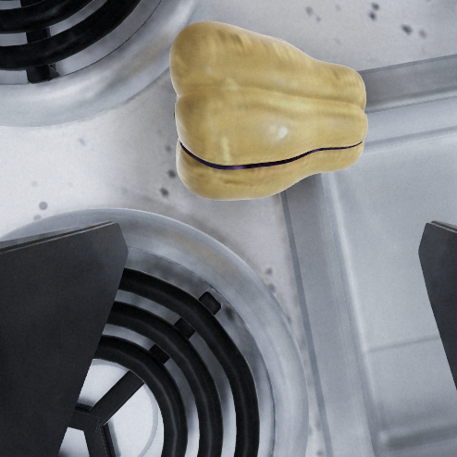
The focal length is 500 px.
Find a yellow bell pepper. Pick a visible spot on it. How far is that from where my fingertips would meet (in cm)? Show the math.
Where the fingertips would meet: pixel (272, 235), depth ≈ 12.4 cm
Yellow bell pepper: pixel (222, 73), depth ≈ 12.1 cm
Forward = object depth - fingertip depth = 12.1 - 12.4 = -0.3 cm
Right of the fingertips ≈ -1.2 cm
Down from the fingertips ≈ -4.0 cm
Distance = √(forward² + right² + down²) = √((-0.3)² + (-1.2)² + (-4.0)²) = 4.2 cm
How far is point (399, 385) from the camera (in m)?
0.24
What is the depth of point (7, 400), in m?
0.08
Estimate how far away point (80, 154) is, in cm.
17.1
